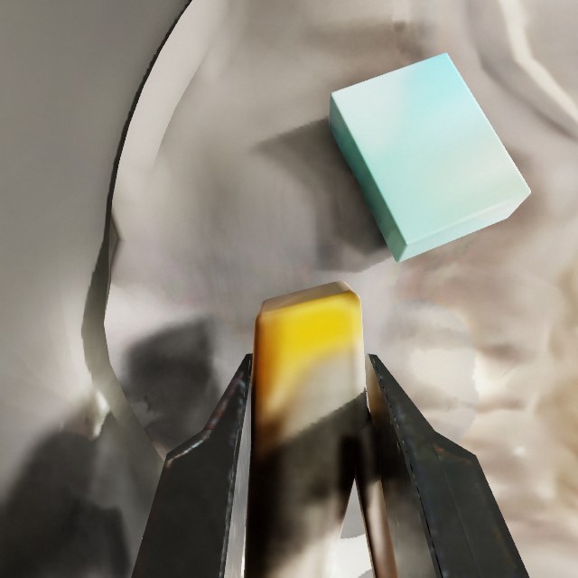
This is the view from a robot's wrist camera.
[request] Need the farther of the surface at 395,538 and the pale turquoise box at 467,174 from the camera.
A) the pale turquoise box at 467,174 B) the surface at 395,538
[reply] A)
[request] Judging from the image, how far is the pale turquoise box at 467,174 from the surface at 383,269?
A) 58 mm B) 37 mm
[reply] B)
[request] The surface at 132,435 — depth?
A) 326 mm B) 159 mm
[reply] B)
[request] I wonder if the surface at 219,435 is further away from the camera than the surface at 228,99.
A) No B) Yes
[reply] A)
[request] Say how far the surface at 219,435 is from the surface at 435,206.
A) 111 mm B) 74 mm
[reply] B)
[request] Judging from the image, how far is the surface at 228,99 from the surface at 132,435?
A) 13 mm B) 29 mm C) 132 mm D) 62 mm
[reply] C)
